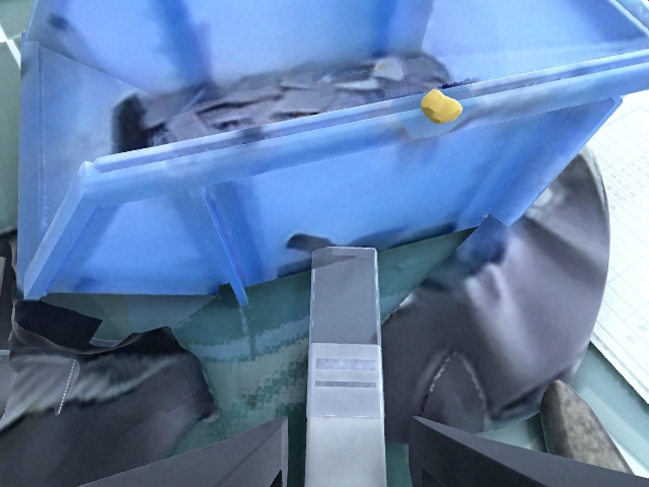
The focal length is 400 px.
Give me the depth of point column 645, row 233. 153mm
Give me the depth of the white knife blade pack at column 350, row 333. 124mm
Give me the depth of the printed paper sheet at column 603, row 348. 133mm
